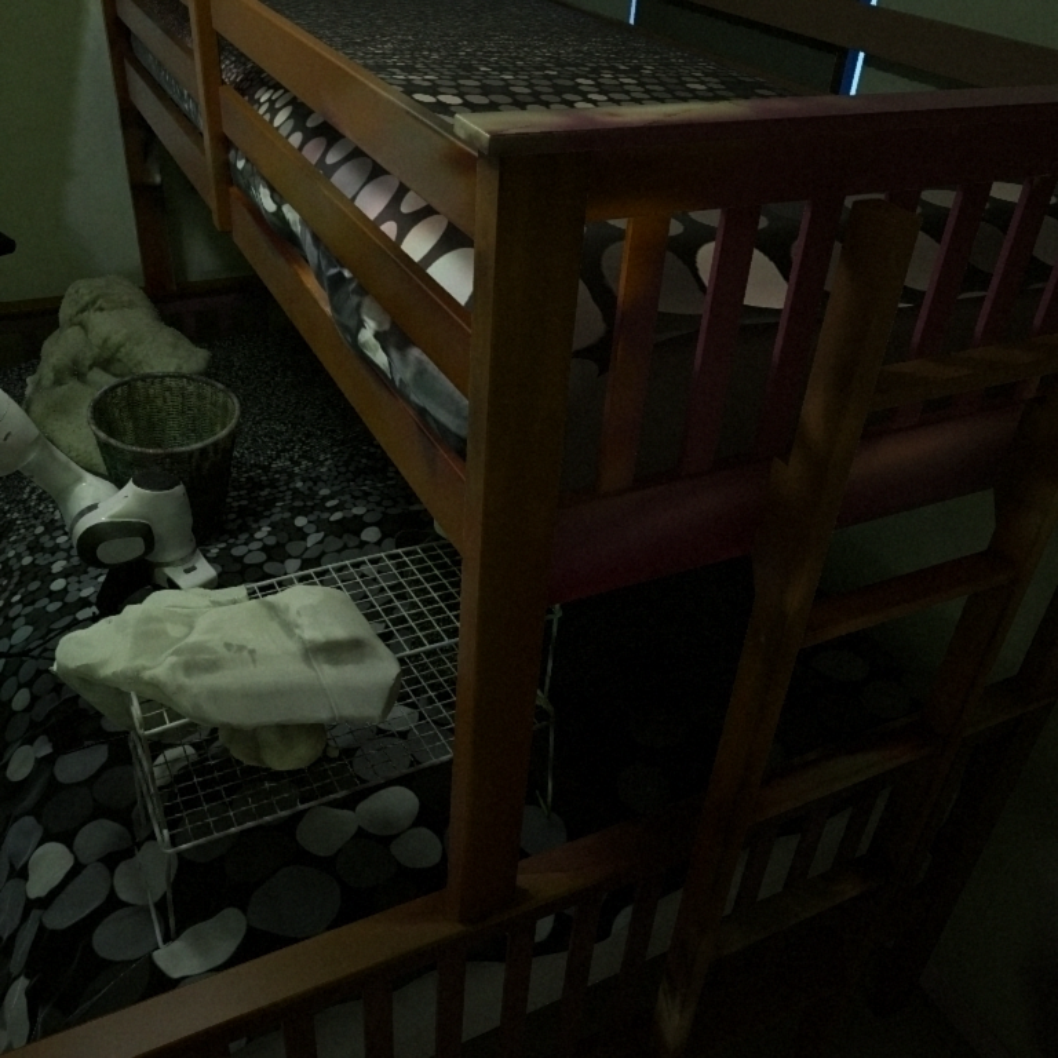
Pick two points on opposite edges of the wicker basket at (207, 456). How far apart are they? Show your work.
Actual span ≈ 24.4 cm
Opposite edges: (96, 440), (231, 463)
Span in the image = √((231 − 96)² + (463 − 440)²) = 137 px
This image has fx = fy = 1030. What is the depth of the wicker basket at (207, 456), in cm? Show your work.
Distance = focal length × actual span ÷ span in the image = 1030 × 24.4 ÷ 137 = 183.4 cm
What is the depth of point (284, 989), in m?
1.146
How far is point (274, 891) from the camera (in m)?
1.394
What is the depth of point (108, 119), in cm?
257.5
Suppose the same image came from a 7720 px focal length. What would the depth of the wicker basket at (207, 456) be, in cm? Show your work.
Distance = focal length × actual span ÷ span in the image = 7720 × 24.4 ÷ 137 = 1374.9 cm
